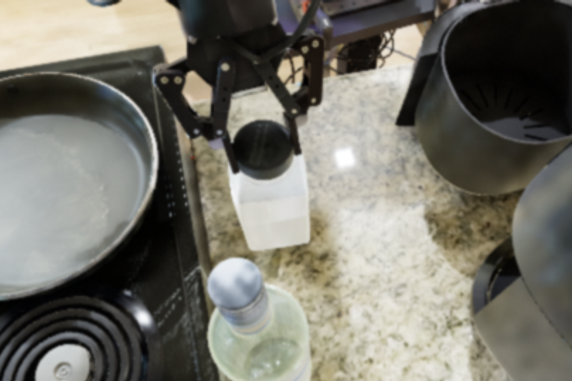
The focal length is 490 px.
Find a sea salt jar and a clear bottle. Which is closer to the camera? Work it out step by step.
Sea salt jar: pixel (259, 208), depth ≈ 48.0 cm
Clear bottle: pixel (261, 337), depth ≈ 32.6 cm
Depths: 32.6 < 48.0
Closer to the camera: clear bottle
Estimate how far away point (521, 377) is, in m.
0.492
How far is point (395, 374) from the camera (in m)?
0.547
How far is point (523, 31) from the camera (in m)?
0.636
